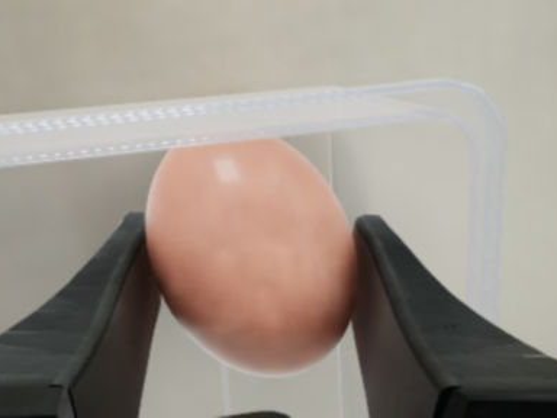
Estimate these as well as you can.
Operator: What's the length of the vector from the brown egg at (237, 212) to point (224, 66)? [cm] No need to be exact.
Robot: 6 cm.
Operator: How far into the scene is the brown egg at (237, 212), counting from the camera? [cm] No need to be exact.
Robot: 12 cm.
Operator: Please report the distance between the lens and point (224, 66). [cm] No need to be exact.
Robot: 16 cm.
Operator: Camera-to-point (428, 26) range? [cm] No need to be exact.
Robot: 17 cm.
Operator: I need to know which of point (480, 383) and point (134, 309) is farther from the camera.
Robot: Point (134, 309).
